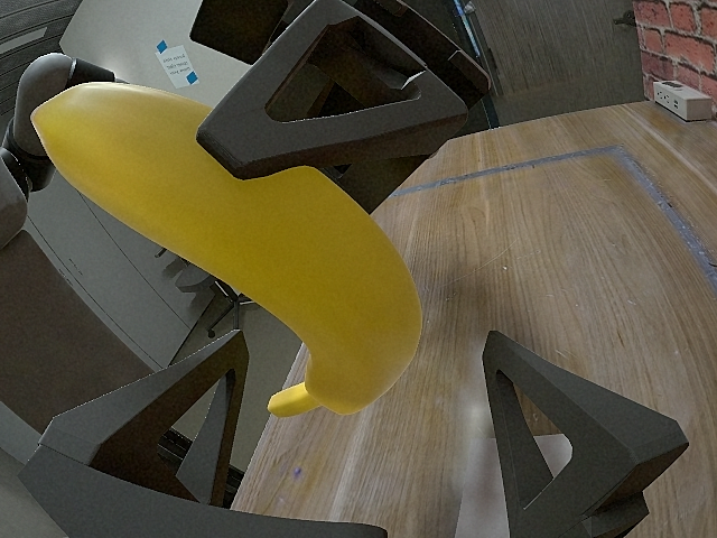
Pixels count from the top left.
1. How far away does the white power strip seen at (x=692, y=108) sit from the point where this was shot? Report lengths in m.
Looks like 0.342 m.
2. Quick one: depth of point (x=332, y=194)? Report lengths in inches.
That's 2.8 in.
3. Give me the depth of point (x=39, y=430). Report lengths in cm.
Somewhere near 22.1 cm.
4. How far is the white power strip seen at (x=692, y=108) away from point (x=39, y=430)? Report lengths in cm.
That's roughly 108.1 cm.
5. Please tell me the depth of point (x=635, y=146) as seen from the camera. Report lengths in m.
The camera is 0.391 m from point (x=635, y=146).
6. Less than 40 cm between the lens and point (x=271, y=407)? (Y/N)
Y.
